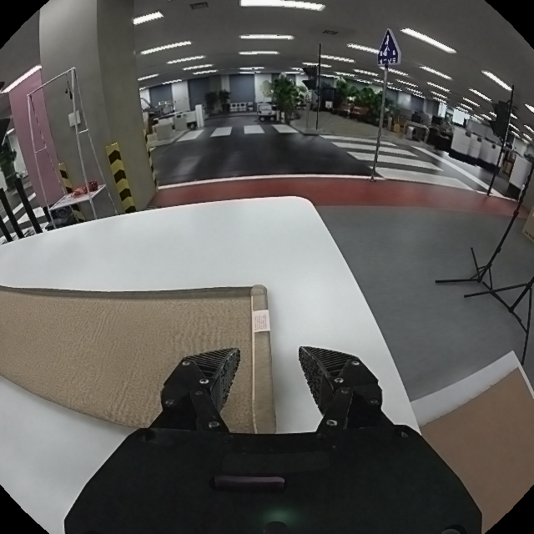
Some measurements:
TCP vertical move in camera frame for the spot at x=246, y=315 ... Up.
vertical fingertip jog to the spot at x=161, y=266 in wrist frame ... Up: 2.5 inches.
sideways offset of the spot at x=161, y=266 from fingertips ... Left: 6.1 inches.
left or right from the gripper to the spot at x=310, y=224 ... Right.
the spot at x=246, y=315 L-R distance from jaws ... Left: 0.9 inches.
